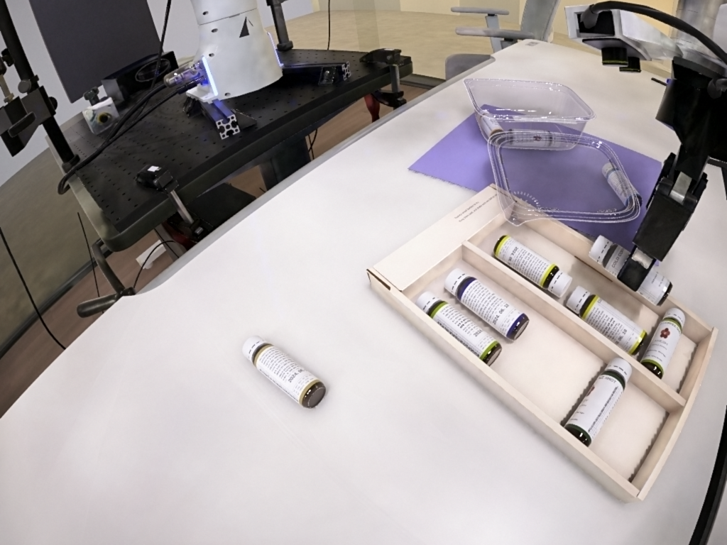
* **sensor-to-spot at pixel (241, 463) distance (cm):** 24.1
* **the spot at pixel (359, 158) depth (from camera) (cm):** 50.0
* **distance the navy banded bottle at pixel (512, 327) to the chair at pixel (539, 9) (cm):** 183.9
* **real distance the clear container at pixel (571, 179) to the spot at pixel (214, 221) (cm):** 80.5
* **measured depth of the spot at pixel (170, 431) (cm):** 26.2
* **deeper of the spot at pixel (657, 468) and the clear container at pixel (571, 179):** clear container at pixel (571, 179)
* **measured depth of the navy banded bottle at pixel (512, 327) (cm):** 26.6
